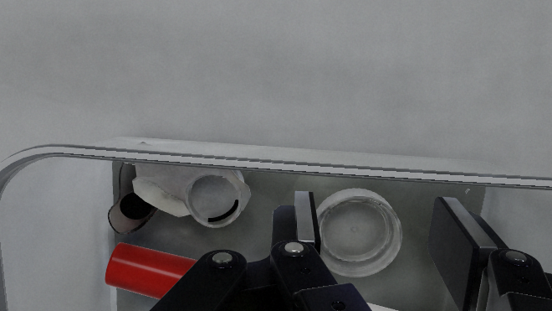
dist the point at (403, 111) to the point at (53, 51) (cm): 12
camera range to the point at (352, 143) (cm): 17
Euclidean the point at (1, 74)–the point at (352, 143) (cm): 12
the point at (241, 199) depth value (cm): 16
camera depth of the point at (300, 25) (cm): 15
straight-line distance the point at (274, 81) to the point at (300, 25) (cm): 2
estimated depth of the point at (403, 111) (cm): 16
